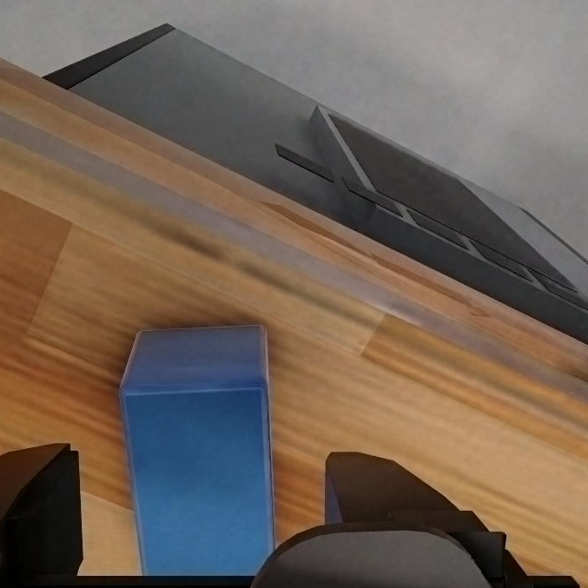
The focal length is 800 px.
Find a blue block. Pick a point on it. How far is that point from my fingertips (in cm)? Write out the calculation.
Where the fingertips would meet: at (203, 500), depth ≈ 14.2 cm
Blue block: at (208, 493), depth ≈ 16.0 cm
Forward = object depth - fingertip depth = 16.0 - 14.2 = 1.8 cm
Right of the fingertips ≈ 0.0 cm
Down from the fingertips ≈ 0.2 cm
Total distance = √(forward² + right² + down²) = √(1.8² + 0.0² + 0.2²) = 1.8 cm
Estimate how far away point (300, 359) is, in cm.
18.1
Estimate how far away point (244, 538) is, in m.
0.164
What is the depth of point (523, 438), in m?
0.189
